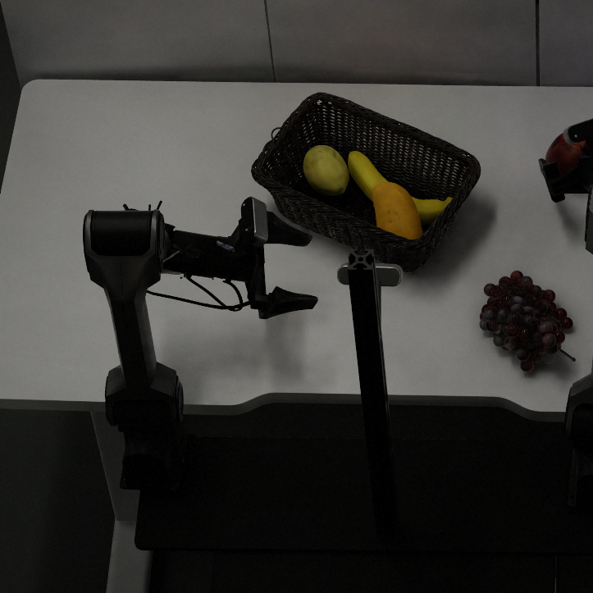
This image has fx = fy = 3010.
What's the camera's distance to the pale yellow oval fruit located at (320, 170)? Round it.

4.3 meters

